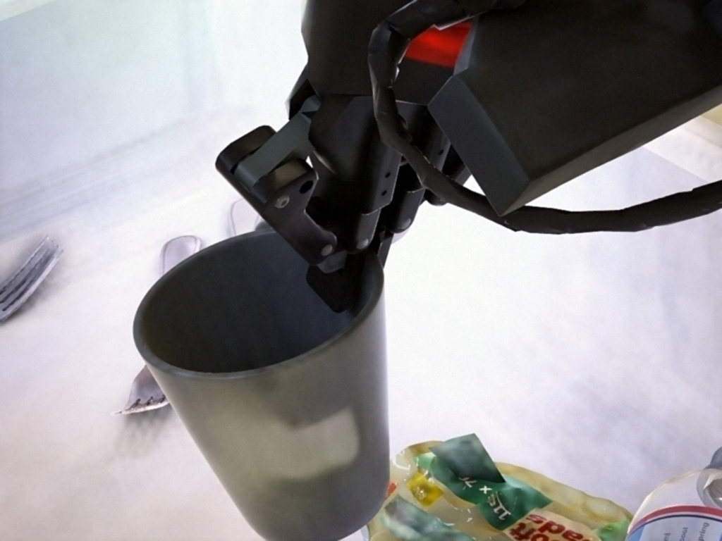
A string stretched from the utensil @ (3, 298) to the point at (335, 338) would measure 18.8in.
The distance between the lens and the utensil @ (3, 298) is 40.1in.
The distance from the camera to the point at (682, 58) comes out to 19.6in.
Comparing how far the point at (75, 346) and the point at (335, 338) are from the camera, the farther is the point at (75, 346).
The range from the camera to the point at (261, 307) is 26.3in.
